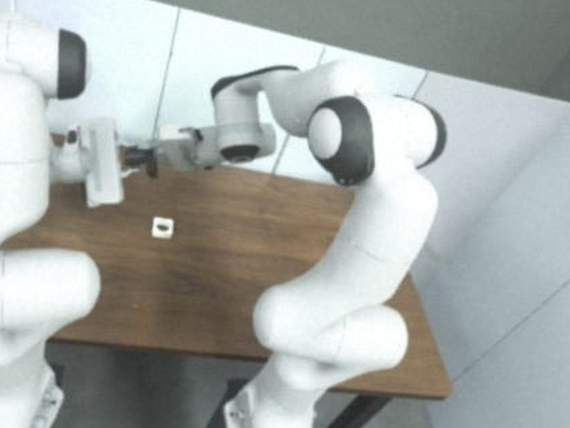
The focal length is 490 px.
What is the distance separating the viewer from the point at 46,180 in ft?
2.064

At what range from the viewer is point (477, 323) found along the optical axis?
1.898 metres

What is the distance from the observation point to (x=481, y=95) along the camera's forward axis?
1.489 meters

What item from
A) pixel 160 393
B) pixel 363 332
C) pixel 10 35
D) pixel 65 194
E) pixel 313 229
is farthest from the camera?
pixel 160 393

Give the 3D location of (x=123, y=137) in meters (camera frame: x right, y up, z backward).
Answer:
(-0.493, 0.234, -1.432)

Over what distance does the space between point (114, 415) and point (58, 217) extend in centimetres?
81.4

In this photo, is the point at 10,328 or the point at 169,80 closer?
the point at 10,328

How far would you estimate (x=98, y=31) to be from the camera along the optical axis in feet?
3.875

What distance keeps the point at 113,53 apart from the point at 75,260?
756 mm

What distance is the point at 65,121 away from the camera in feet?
4.476

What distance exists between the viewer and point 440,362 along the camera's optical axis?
1.298 m

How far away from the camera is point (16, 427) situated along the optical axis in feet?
2.573

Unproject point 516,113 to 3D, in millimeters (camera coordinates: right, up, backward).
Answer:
(721, 321, -1566)

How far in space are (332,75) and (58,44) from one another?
39.1 centimetres

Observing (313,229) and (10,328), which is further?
(313,229)

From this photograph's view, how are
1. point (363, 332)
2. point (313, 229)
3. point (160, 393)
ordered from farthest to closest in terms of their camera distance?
point (160, 393) → point (313, 229) → point (363, 332)

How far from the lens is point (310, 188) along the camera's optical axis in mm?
1603

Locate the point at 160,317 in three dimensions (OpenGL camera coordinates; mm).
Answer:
(-283, -232, -1101)

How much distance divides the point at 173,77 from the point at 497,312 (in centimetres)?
136.6

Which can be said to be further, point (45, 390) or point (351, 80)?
point (45, 390)

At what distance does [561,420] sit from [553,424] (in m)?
0.034

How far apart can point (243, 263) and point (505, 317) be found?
1011 millimetres

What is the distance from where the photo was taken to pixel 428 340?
4.374ft
